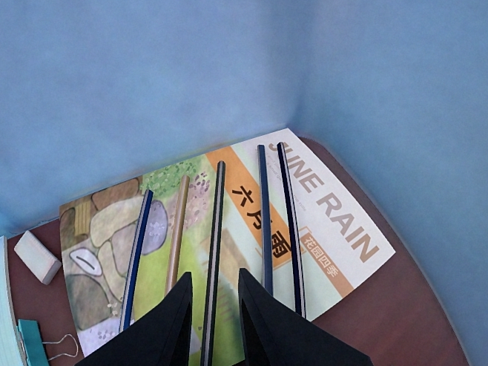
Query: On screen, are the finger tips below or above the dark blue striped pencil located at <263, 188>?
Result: Below.
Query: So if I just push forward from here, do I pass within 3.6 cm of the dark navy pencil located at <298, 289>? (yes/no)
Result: No.
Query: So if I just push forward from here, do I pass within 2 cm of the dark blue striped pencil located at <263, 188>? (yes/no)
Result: No.
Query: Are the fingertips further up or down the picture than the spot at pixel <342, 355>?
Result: Up.
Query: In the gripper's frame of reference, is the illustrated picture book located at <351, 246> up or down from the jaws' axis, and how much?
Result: 1.9 cm down.
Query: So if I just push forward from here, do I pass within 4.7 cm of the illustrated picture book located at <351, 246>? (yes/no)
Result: No.
